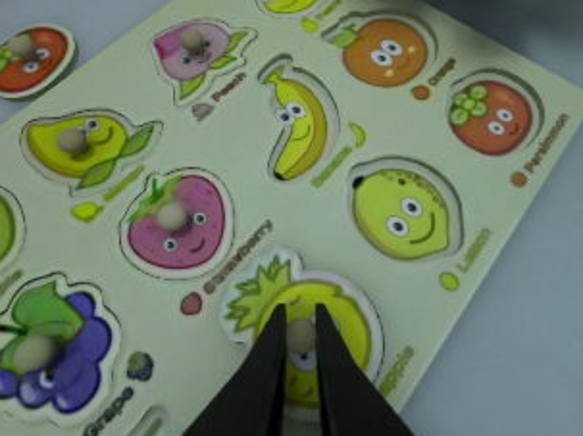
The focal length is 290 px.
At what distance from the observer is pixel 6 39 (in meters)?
0.171

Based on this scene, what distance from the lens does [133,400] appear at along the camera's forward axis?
0.116 m

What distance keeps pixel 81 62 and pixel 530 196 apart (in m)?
0.249

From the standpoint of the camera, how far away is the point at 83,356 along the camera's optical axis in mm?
121

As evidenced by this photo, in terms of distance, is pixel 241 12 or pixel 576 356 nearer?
pixel 576 356

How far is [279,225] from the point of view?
0.129m

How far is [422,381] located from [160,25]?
22.3 cm

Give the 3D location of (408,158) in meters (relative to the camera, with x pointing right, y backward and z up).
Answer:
(0.058, -0.134, 0.030)

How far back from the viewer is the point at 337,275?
0.118m

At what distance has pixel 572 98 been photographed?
13.6 centimetres

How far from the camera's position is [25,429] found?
0.116 meters

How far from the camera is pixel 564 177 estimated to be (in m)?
0.133

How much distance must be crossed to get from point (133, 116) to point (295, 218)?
0.099 meters

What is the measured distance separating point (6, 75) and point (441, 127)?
23.7cm

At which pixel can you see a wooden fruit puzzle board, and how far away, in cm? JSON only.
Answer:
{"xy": [412, 93], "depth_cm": 14.2}

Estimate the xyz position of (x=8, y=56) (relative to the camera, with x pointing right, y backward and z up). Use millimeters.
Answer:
(-160, -167, 94)

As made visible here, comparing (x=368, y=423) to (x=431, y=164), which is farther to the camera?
(x=431, y=164)

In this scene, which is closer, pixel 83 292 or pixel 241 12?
pixel 83 292
